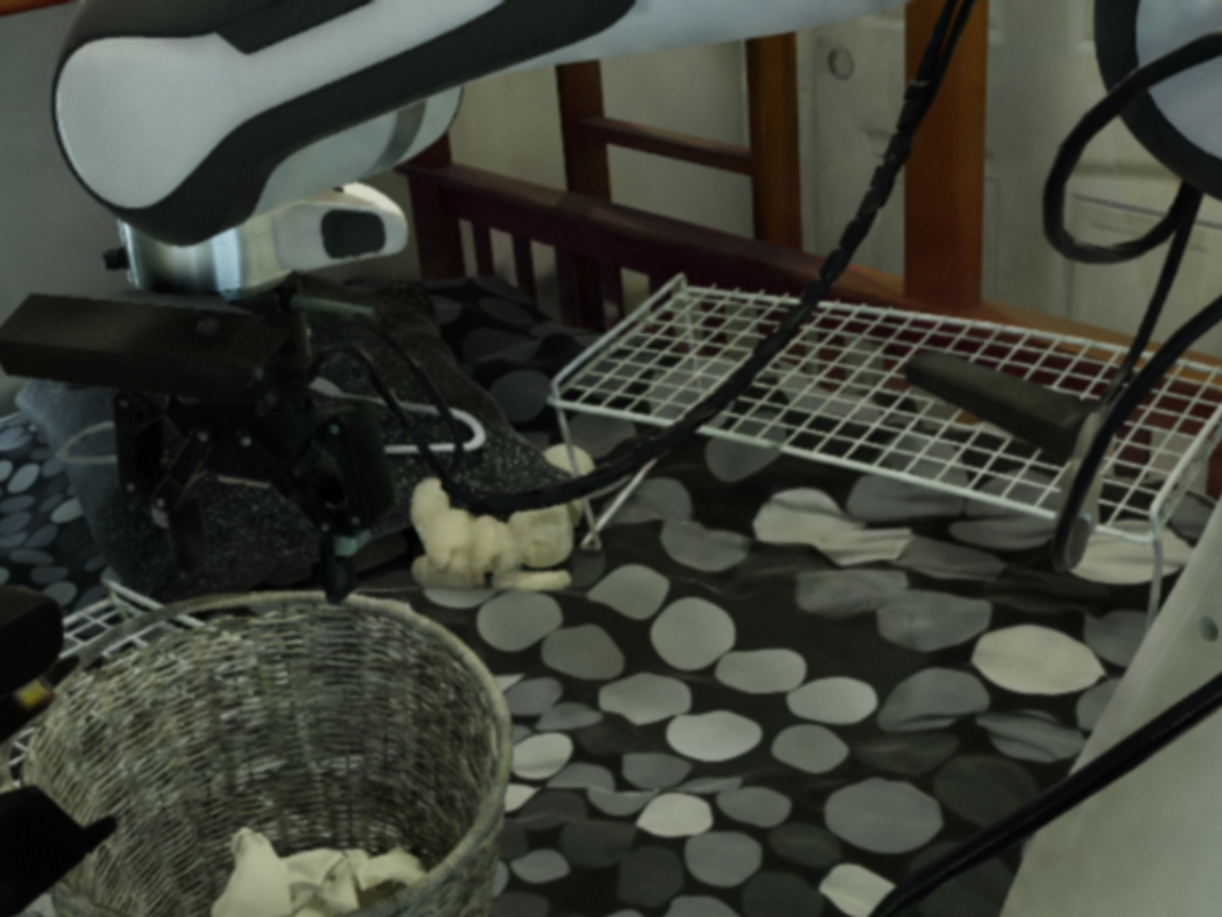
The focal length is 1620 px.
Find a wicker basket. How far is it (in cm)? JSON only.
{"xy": [460, 908], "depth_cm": 86.6}
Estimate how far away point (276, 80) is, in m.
0.56
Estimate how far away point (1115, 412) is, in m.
0.42
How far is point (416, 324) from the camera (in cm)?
192.1
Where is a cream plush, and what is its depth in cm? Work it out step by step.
Location: (452, 554)
Edge pixels: (417, 533), (572, 539)
Size in the image = sqrt((572 - 417)^2 + (539 - 533)^2) = 155 px
Actual size: about 15.0 cm
Distance = focal length * actual size / size in the image = 1620 * 15.0 / 155 = 156.8 cm
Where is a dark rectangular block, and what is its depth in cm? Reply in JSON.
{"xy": [1055, 418], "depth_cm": 125.7}
